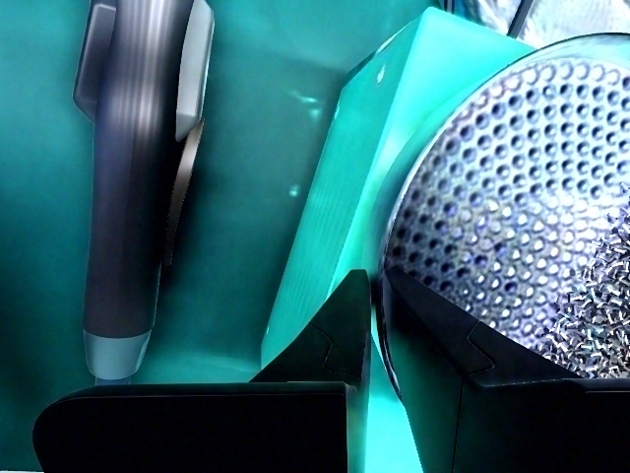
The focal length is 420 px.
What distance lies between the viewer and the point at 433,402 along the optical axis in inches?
2.82

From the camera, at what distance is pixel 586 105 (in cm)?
11.6

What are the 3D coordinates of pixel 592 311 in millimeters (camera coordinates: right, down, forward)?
(86, 23, 131)

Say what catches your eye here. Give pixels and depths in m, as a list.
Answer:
- black cable (523, 11): 0.202 m

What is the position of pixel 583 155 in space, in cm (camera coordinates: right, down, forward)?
(7.6, -2.3, 12.0)

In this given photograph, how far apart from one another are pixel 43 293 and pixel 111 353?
5.4cm

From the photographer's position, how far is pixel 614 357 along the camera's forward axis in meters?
0.14

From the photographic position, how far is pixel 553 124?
11.5cm

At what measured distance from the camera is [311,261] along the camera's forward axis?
0.540 feet

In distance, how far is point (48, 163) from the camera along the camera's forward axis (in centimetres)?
20.1

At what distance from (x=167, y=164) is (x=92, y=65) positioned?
1.83 inches

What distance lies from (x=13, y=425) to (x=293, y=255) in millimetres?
176

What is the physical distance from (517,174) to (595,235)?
0.112 feet

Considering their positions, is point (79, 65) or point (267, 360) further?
point (267, 360)

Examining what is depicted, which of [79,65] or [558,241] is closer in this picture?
[558,241]

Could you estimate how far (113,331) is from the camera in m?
0.19

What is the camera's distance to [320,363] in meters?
0.06

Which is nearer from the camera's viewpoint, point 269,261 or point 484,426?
point 484,426
